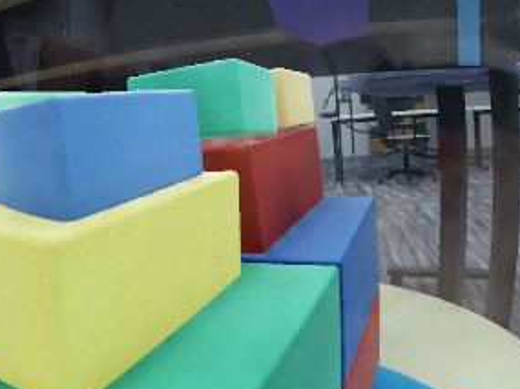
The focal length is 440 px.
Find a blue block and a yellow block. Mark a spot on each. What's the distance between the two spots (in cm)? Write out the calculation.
Blue block: at (46, 163), depth ≈ 6.0 cm
Yellow block: at (15, 300), depth ≈ 5.5 cm
Difference across the image ≈ 1.9 cm
Depth difference = 6.0 − 5.5 = 0.5 cm
Total distance = √(difference across the image² + depth difference²) = √(1.9² + 0.5²) = 2.0 cm
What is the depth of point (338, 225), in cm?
12.7
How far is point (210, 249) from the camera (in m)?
0.085
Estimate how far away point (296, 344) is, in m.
0.066
